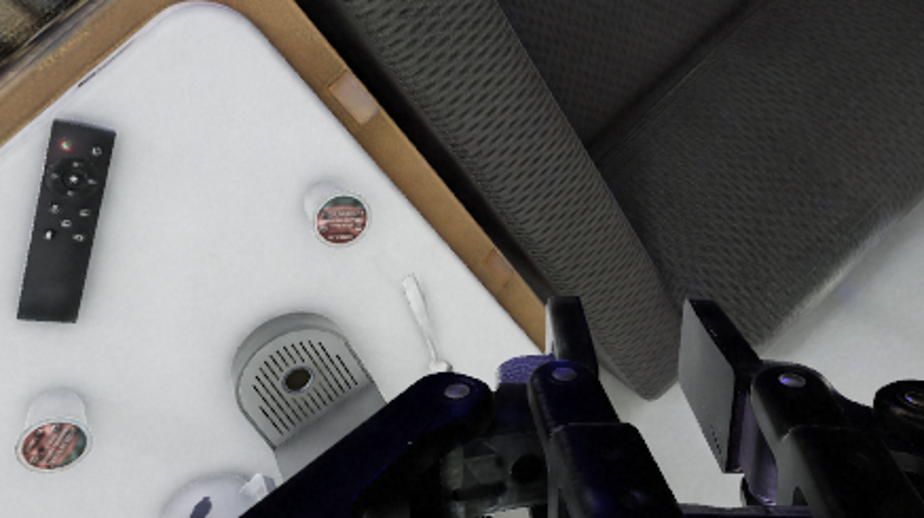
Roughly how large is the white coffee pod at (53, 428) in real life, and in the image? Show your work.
Actual size ≈ 6.0 cm
Edges: (53, 391), (53, 473)
Apparent size = 473 − 391 = 82 px
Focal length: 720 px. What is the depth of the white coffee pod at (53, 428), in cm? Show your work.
Depth = focal length × actual size / apparent size = 720 × 6.0 / 82 = 52.7 cm
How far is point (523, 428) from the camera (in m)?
0.117
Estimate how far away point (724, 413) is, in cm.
13.6
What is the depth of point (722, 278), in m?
0.900
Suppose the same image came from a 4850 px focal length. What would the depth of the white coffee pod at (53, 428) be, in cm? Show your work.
Depth = focal length × actual size / apparent size = 4850 × 6.0 / 82 = 354.9 cm
